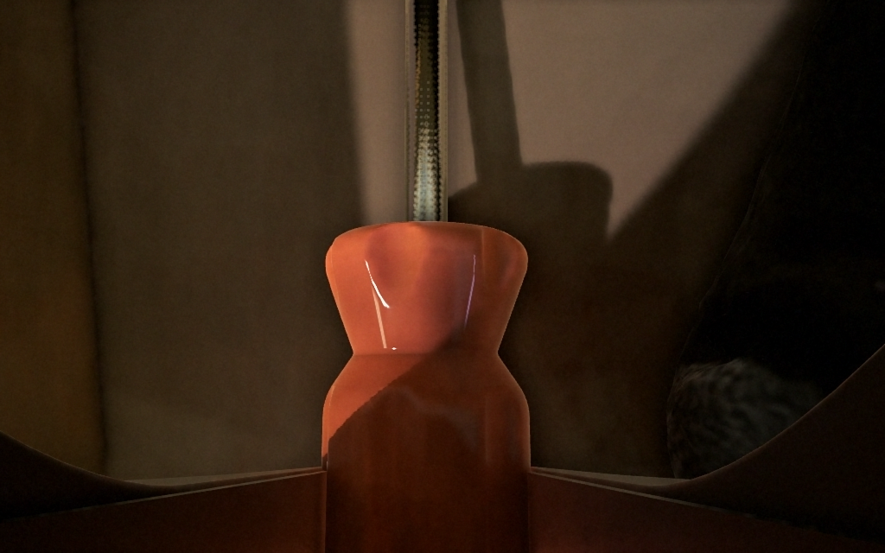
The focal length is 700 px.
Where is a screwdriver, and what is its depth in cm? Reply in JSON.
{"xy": [428, 470], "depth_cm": 8.7}
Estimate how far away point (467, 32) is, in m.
0.12
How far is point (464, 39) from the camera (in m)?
0.12
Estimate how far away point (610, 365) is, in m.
0.11
